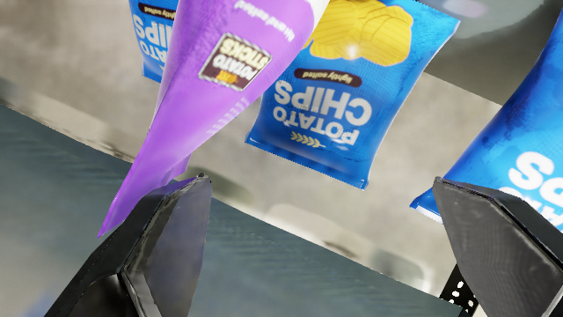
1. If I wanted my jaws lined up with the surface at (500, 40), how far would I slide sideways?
21.9 cm right
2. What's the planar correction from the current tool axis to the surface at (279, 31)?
1.8 cm left; 4.2 cm up
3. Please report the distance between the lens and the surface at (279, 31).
Approximately 17.0 cm
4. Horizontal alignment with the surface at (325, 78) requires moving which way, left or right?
Right
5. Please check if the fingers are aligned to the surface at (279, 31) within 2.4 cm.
Nope
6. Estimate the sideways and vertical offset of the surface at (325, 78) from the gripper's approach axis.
3.1 cm right; 2.8 cm down
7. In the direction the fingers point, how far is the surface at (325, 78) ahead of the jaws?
Approximately 27.4 cm
